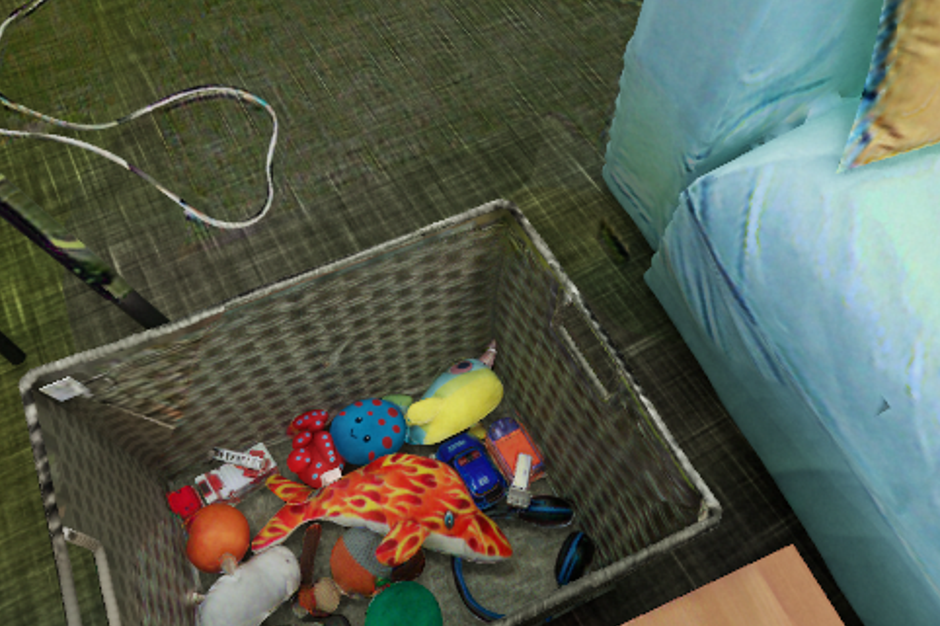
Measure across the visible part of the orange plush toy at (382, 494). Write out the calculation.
Real size ≈ 12.2 cm
Opposite edges: (382, 456), (382, 563)
Size in pixels = 563 - 456 = 107 px
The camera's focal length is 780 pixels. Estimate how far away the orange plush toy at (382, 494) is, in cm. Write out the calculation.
Depth = focal length · real size / size in pixels = 780 · 12.2 / 107 = 88.9 cm
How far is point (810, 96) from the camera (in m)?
0.79
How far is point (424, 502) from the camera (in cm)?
88.2
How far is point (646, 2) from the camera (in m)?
0.80
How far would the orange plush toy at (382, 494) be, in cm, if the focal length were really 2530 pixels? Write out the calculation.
Depth = focal length · real size / size in pixels = 2530 · 12.2 / 107 = 288.5 cm
